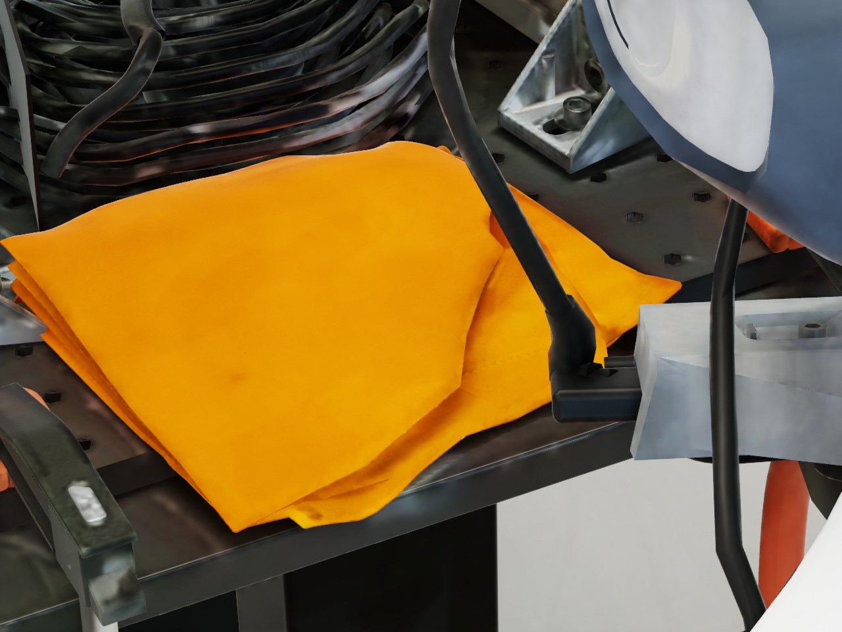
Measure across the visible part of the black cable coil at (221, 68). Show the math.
Actual span ~ 5.3 cm
Edge pixels: (221, 3), (221, 166)
Span in pixels = 166 - 3 = 163 px
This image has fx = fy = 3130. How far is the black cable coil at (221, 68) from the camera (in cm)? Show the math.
Distance = focal length * actual span / span in pixels = 3130 * 5.3 / 163 = 101.8 cm
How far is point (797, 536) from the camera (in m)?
1.096
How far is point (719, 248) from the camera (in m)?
0.591
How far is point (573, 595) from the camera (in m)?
1.929
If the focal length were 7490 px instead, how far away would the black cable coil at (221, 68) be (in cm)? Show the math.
Distance = focal length * actual span / span in pixels = 7490 * 5.3 / 163 = 243.5 cm
